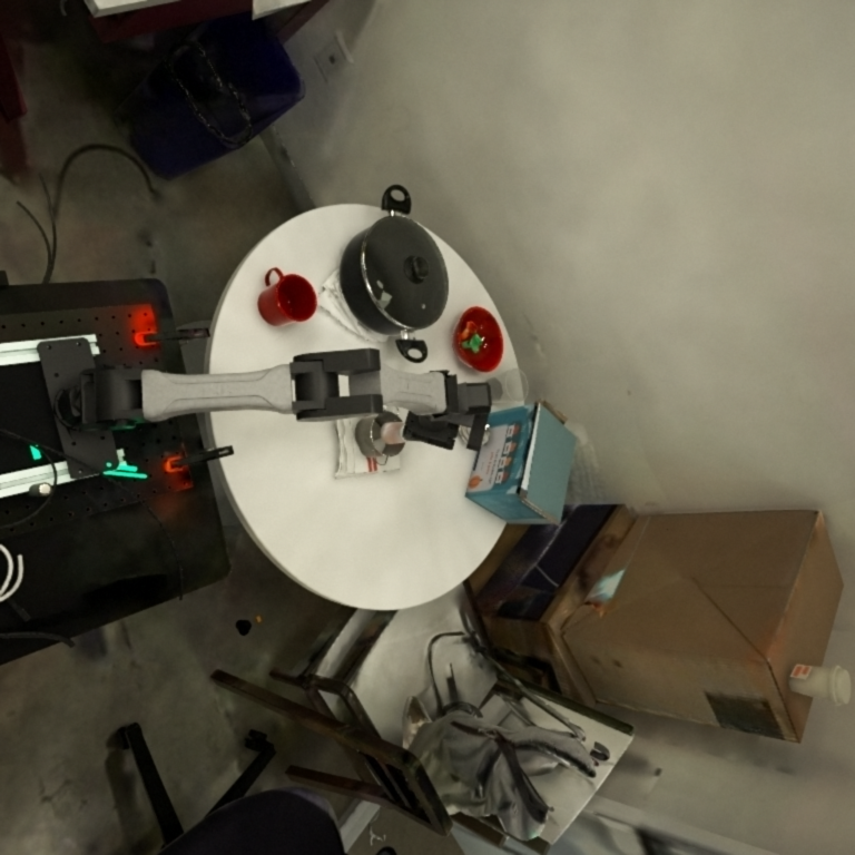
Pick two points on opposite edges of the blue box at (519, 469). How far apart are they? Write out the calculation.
Actual size ≈ 32.4 cm
Edge pixels: (509, 524), (533, 403)
Size in pixels = √((533 − 509)² + (524 − 403)²) = 123 px
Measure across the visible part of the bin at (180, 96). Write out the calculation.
Actual size ≈ 50.8 cm
Edge pixels: (136, 151), (278, 39)
Size in pixels = √((278 − 136)² + (151 − 39)²) = 181 px
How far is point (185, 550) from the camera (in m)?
1.128
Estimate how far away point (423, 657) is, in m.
1.760
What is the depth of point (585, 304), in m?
1.900
